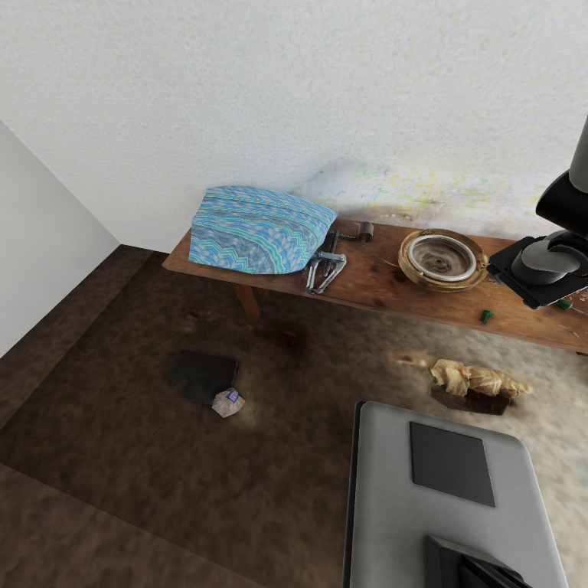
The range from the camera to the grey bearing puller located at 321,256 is 63.3 centimeters.
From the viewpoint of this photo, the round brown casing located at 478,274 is 53.7 centimeters away.
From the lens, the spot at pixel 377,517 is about 54.5 centimeters away.
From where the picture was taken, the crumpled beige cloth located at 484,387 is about 83.2 centimeters away.
